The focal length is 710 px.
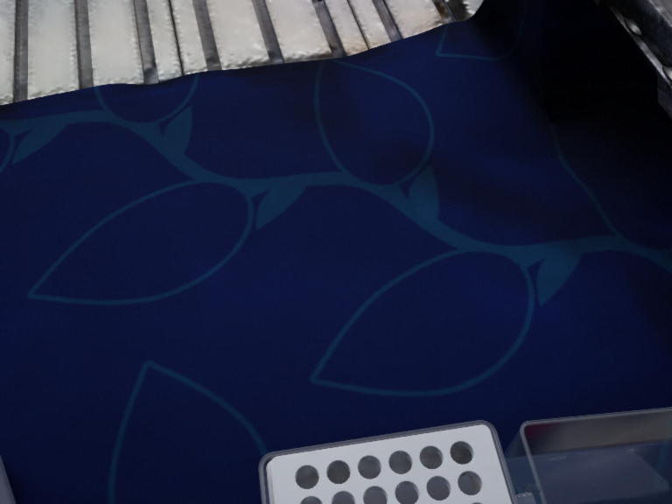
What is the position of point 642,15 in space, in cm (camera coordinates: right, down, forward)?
(16.0, -12.4, 37.0)

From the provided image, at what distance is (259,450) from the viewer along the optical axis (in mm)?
303

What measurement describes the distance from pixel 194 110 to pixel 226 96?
22 millimetres

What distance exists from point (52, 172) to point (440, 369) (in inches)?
9.51

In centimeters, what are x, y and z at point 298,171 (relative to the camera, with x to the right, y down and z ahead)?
(-2.1, -4.5, 39.7)

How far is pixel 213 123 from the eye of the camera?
1.379 feet

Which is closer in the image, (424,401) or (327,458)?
(327,458)

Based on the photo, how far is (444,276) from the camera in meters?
0.354

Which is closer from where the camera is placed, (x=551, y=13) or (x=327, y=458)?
(x=327, y=458)

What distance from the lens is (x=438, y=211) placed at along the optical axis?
37.9 cm

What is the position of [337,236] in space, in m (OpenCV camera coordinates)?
(0.001, -0.008, 0.370)

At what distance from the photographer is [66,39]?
0.470m

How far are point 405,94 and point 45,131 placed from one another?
21.6 cm

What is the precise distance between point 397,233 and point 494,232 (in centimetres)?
5.1

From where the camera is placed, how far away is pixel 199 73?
0.447 m

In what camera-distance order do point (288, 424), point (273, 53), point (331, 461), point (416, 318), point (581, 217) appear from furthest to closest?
point (273, 53) > point (581, 217) > point (416, 318) > point (288, 424) > point (331, 461)

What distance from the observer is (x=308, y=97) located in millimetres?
432

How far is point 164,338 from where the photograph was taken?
336mm

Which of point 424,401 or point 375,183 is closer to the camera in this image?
point 424,401

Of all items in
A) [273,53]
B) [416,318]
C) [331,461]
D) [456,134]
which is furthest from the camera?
[273,53]

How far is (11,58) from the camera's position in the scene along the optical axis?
460 mm

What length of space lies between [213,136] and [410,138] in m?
0.115

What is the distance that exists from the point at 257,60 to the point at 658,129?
242mm
